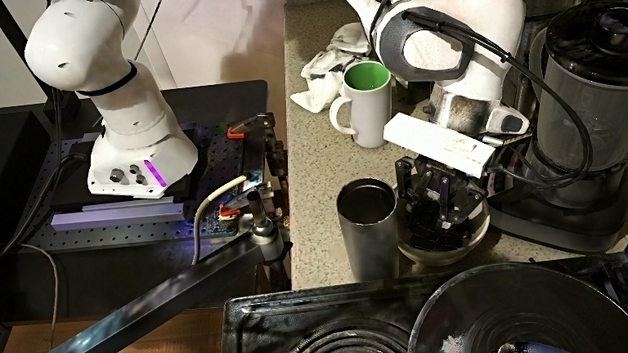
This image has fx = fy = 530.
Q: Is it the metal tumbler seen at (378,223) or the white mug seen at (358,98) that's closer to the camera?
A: The metal tumbler
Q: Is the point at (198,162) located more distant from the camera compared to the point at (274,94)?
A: No
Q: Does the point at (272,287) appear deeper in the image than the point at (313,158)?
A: Yes
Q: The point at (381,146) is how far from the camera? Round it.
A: Approximately 101 centimeters
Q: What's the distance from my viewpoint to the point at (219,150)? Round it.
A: Approximately 113 centimeters
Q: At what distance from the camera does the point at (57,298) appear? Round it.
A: Approximately 92 centimeters
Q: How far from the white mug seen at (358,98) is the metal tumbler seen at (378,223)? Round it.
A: Approximately 31 centimeters
